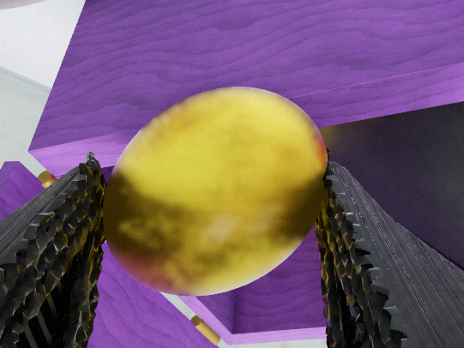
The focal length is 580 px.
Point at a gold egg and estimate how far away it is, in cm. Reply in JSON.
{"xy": [185, 177], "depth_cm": 11.1}
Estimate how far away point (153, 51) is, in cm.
18.7
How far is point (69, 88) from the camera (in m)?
0.190
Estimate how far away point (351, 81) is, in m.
0.148
